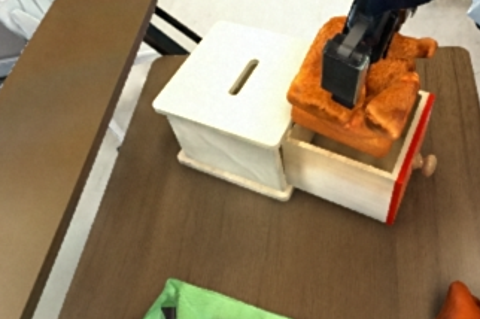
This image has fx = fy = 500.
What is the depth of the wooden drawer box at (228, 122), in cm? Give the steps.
True size: about 18.1 cm
Opposite edges: (217, 177), (250, 26)
Size in pixels = sqrt((250 - 217)^2 + (177 - 26)^2) = 155 px
Distance = focal length * true size / size in pixels = 500 * 18.1 / 155 = 58.4 cm
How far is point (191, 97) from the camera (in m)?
0.54
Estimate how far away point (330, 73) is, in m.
0.37
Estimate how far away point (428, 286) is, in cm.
47.5
